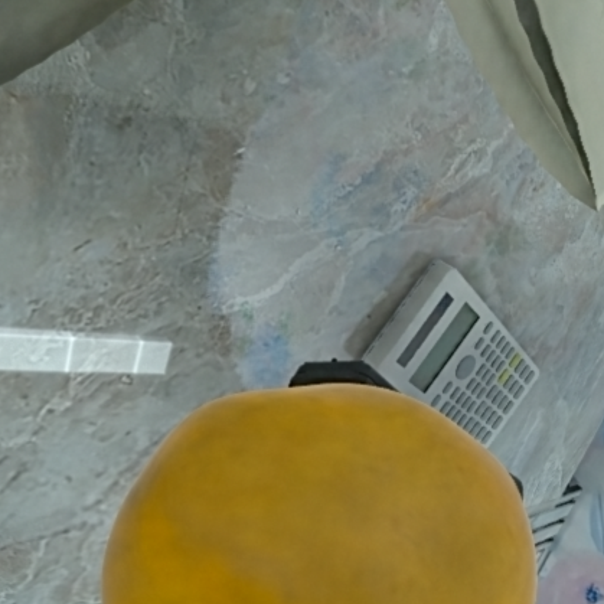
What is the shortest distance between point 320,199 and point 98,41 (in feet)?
0.424

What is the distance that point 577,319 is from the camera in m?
0.487

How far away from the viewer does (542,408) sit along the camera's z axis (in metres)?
0.519

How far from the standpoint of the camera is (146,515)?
0.080 meters

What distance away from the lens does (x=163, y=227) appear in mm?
262

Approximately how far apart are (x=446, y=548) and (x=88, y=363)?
225 millimetres

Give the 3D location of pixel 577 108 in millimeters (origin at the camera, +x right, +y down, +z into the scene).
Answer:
(51, -37, 109)

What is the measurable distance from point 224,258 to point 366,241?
8.1 centimetres

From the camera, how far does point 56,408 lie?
0.877ft

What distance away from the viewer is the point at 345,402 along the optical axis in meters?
0.087

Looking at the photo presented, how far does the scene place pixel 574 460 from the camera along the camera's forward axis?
0.622 metres

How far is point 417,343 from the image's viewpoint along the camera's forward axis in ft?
1.176

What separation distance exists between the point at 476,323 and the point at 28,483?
27.2 centimetres

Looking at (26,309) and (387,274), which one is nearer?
(26,309)

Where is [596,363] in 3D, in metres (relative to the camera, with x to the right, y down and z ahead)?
(0.273, 0.055, 0.546)
